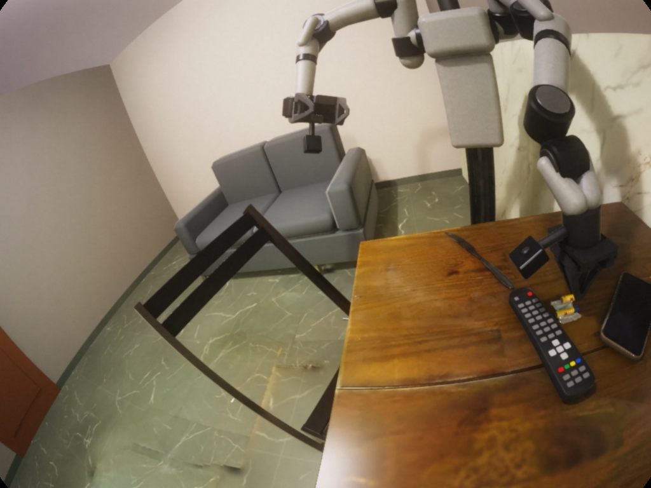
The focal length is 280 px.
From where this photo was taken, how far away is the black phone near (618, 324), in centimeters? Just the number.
22.3

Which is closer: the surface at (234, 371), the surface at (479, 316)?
surface at (479, 316)

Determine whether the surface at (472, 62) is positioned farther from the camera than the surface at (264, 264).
no

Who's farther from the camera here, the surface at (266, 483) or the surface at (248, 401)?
surface at (266, 483)

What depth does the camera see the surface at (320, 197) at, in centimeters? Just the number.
183.9

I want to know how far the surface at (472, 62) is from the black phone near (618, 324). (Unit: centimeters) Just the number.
68.8

